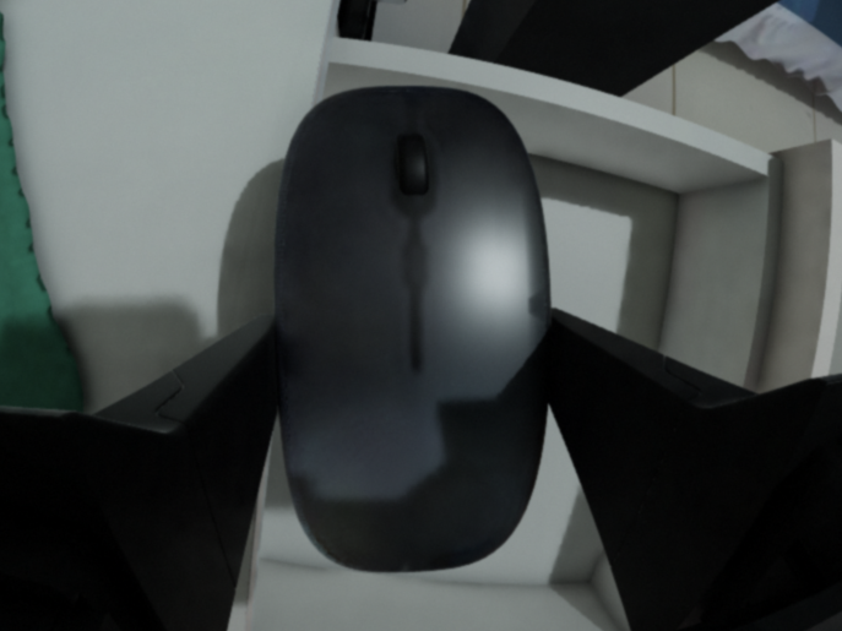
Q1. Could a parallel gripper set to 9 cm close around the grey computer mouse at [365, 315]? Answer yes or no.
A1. Yes.

